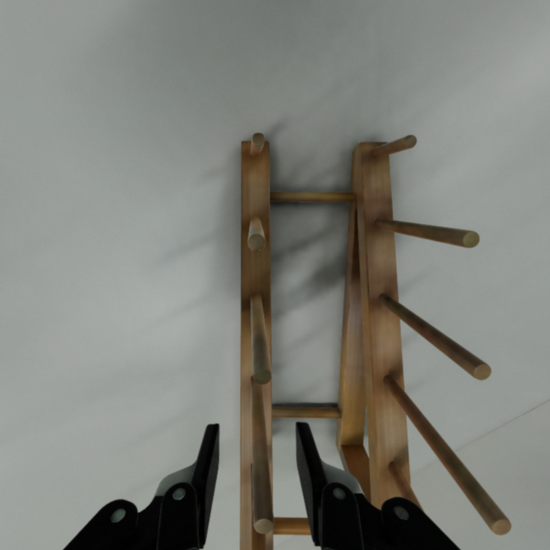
I'd like the distance from the camera to the wooden plate rack @ (381, 381). -> 201 mm
Please give distance of point (19, 188) from the wooden plate rack @ (381, 381). -> 346 mm
Report the depth value at point (230, 237). -> 220 mm
Point (136, 387) — depth? -> 262 mm
Is the gap between the camera and point (19, 188) smaller than 400 mm? -> yes
